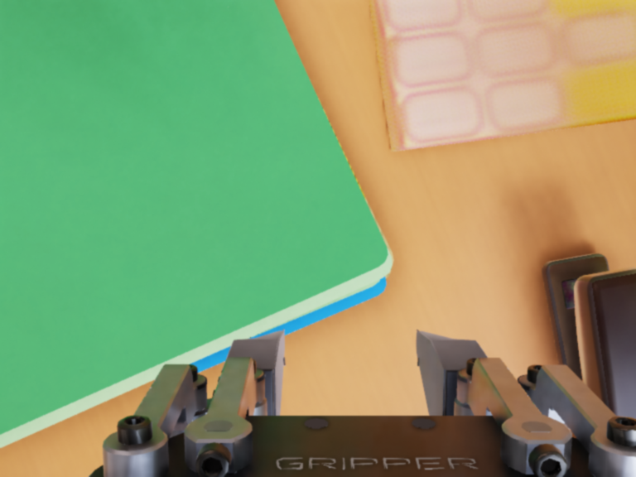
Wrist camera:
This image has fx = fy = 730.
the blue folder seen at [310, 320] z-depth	328mm
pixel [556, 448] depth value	113mm
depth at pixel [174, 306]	324mm
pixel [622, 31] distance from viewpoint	376mm
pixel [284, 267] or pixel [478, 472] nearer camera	pixel [478, 472]
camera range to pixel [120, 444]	113mm
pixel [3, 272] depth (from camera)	324mm
